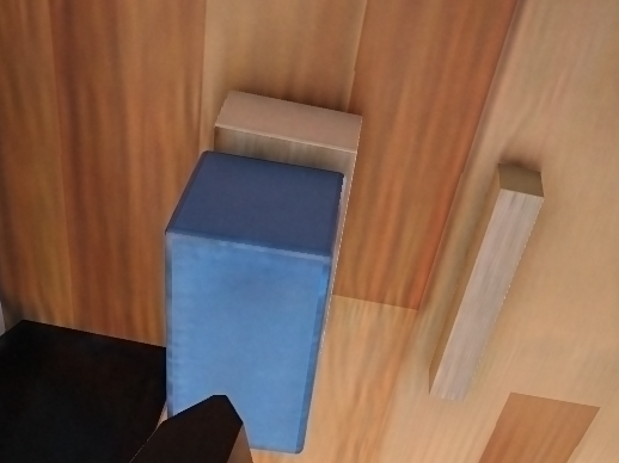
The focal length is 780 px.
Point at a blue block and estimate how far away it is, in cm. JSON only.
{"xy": [258, 215], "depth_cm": 14.0}
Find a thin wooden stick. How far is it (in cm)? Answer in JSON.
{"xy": [482, 294], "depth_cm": 18.7}
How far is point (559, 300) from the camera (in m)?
0.202
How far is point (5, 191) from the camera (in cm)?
18.2
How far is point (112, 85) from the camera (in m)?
0.164
